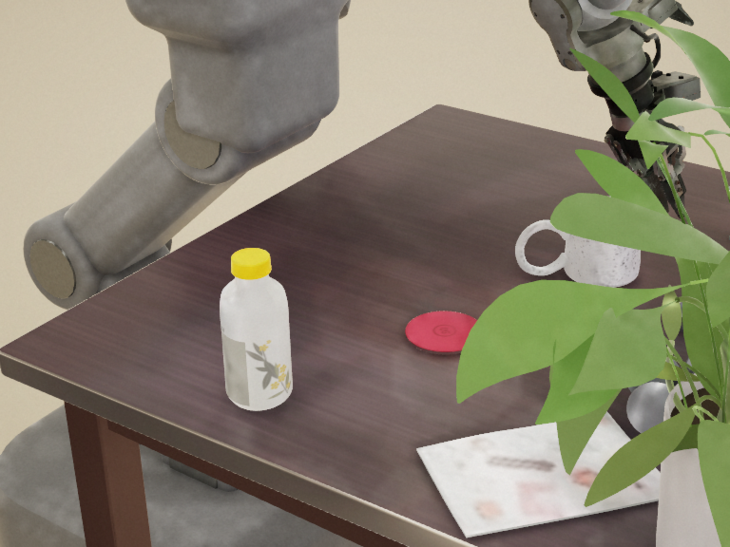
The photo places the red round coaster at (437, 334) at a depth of 5 ft.
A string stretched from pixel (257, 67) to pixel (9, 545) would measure 3 ft.
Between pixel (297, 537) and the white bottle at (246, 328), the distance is 2 ft.
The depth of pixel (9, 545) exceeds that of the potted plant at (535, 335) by 4 ft.
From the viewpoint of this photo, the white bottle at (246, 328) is 4 ft away.
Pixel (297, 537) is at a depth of 6 ft.
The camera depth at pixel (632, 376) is 3 ft.
